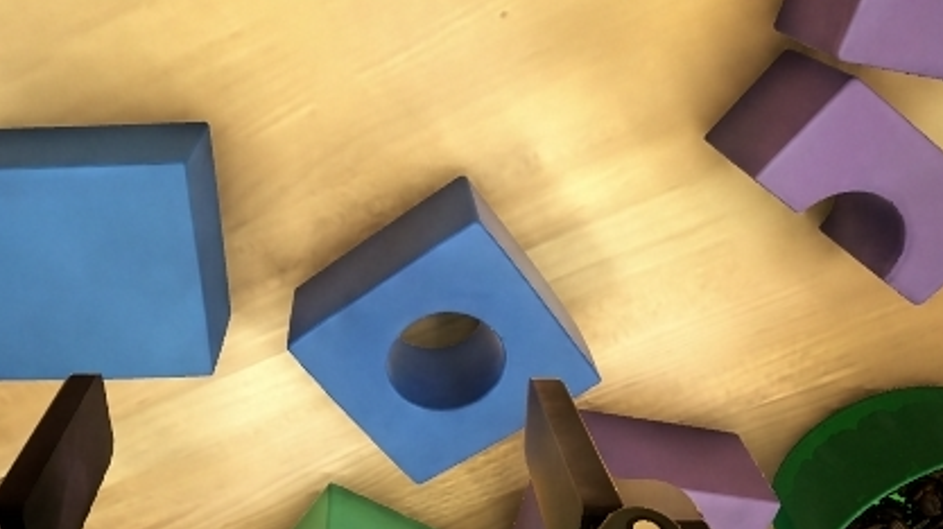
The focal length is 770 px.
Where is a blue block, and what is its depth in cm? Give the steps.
Position in the image: (442, 412)
Edges: (365, 239), (502, 438)
Apparent size = √((502 - 365)² + (438 - 239)²) = 242 px
Real size ≈ 8.2 cm
Depth = focal length · real size / apparent size = 770 · 8.2 / 242 = 26.1 cm
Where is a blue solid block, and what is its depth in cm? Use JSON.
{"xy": [78, 211], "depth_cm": 22.5}
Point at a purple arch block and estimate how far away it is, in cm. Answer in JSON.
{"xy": [799, 132], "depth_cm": 21.7}
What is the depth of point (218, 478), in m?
0.319
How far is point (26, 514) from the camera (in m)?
0.119
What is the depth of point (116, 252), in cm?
23.1
